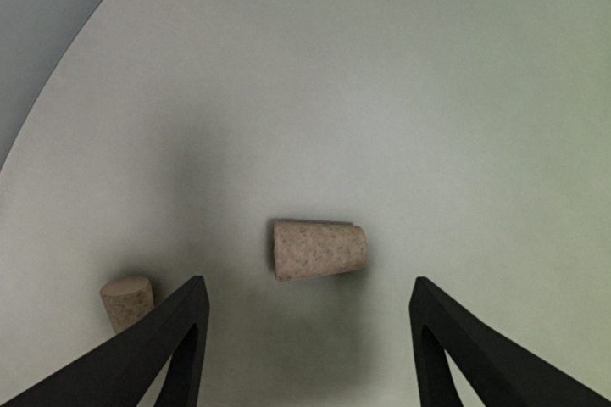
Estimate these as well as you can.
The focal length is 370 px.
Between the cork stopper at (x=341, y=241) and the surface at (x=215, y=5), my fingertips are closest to the cork stopper at (x=341, y=241).
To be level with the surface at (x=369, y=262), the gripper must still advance 0.03m.
